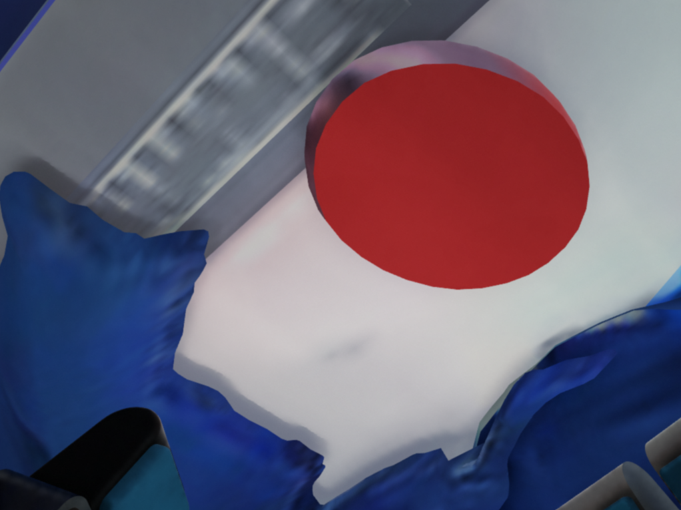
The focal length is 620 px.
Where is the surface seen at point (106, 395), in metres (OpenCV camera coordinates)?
(-0.072, 0.043, 0.192)

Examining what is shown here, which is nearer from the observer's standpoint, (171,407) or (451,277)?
(451,277)

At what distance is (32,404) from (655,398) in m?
0.203

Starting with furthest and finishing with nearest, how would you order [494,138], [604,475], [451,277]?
[604,475] > [451,277] > [494,138]

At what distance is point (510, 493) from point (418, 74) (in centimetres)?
17.7

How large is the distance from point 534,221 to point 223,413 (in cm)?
12.3

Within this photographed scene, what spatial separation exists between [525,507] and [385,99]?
180 mm

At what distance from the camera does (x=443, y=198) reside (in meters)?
0.149

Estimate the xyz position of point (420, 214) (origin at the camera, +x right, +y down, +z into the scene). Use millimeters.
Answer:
(20, -10, 152)

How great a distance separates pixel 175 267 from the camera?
17.4 cm

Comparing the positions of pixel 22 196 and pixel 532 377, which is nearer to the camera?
pixel 22 196

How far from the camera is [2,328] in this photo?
17.5 centimetres

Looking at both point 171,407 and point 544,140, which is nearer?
point 544,140

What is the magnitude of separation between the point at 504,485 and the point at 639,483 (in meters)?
0.087

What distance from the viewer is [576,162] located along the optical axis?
14.6 cm

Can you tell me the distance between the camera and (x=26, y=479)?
0.114m

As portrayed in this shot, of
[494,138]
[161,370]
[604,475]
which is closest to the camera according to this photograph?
[494,138]

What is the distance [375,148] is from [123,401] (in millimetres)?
118

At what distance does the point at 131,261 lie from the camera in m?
0.171

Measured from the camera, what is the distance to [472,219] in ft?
0.505

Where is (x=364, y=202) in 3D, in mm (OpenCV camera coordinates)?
(6, -13, 148)

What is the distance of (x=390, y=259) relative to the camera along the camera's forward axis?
0.160m

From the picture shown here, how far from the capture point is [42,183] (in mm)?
158
